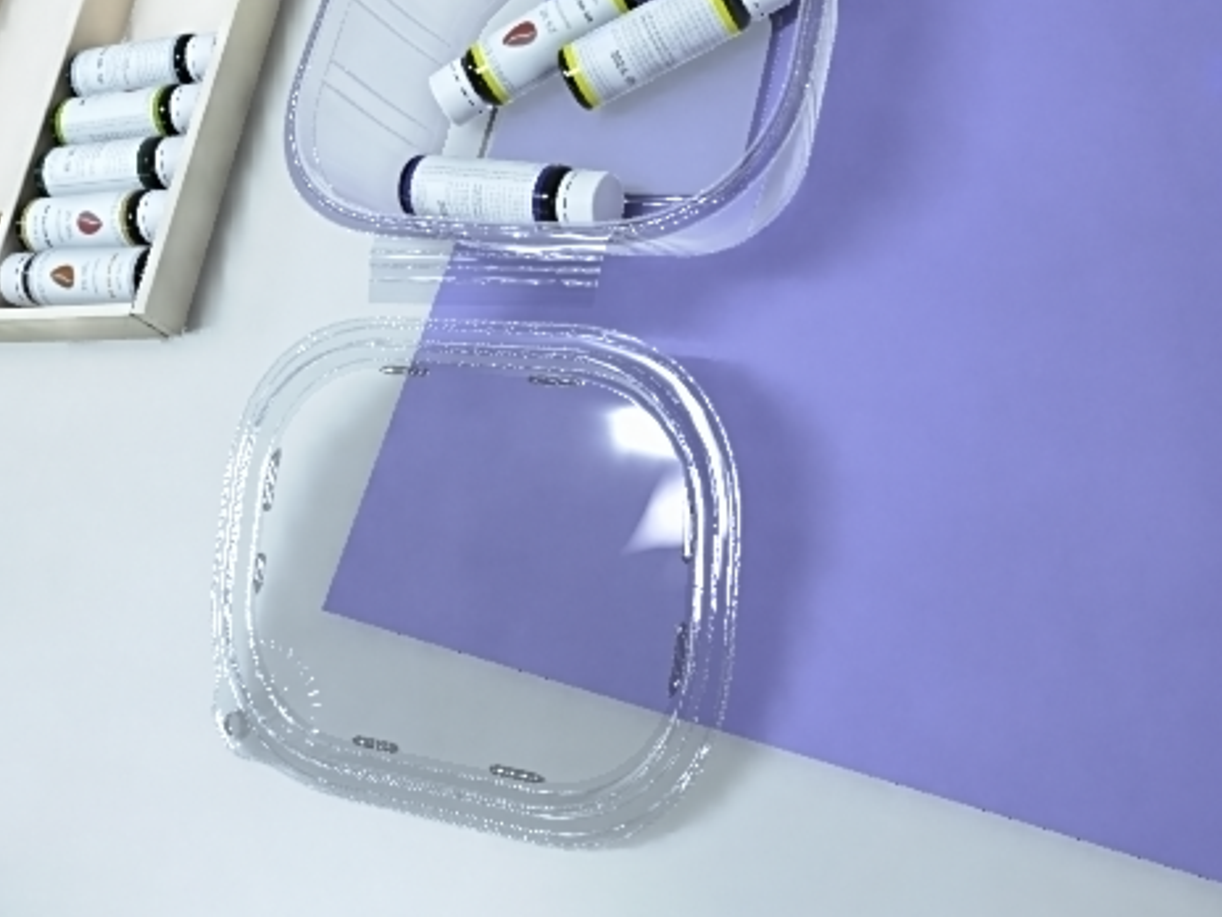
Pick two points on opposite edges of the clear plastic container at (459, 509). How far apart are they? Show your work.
Real span ≈ 14.6 cm
Opposite edges: (458, 827), (492, 321)
Span in pixels = √((492 - 458)² + (827 - 321)²) = 507 px
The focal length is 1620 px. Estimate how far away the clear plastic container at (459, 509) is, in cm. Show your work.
Distance = focal length · real span / span in pixels = 1620 · 14.6 / 507 = 46.7 cm
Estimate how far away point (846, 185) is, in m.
0.50
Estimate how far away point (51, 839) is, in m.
0.53
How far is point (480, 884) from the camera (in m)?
0.46
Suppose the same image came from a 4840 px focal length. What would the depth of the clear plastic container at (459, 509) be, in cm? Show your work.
Distance = focal length · real span / span in pixels = 4840 · 14.6 / 507 = 139.4 cm
